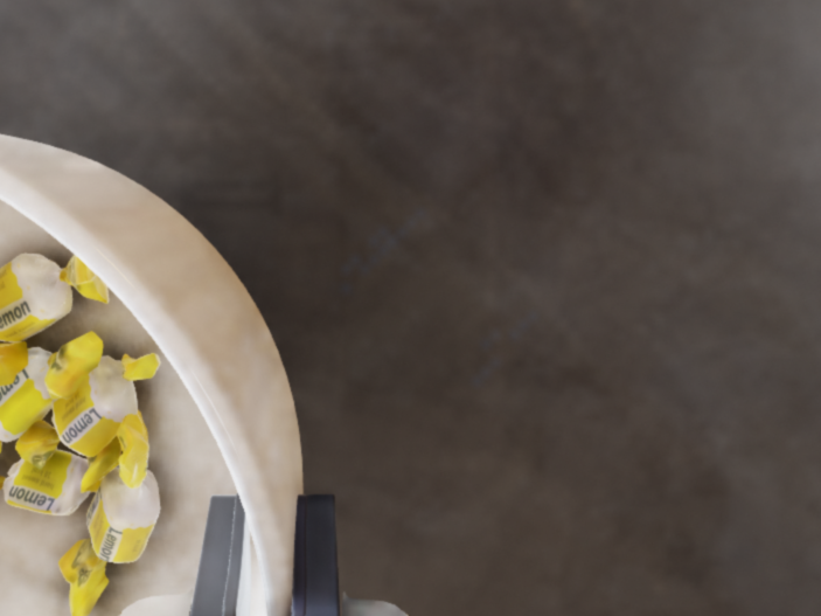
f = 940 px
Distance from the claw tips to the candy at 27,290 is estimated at 8.1cm.
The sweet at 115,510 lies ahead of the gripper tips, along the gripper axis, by 3.5cm.
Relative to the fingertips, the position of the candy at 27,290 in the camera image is higher.
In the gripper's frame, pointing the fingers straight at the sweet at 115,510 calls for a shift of 3.7cm to the left and 1.6cm down.
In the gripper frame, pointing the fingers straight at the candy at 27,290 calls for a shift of 5.7cm to the left and 3.3cm up.
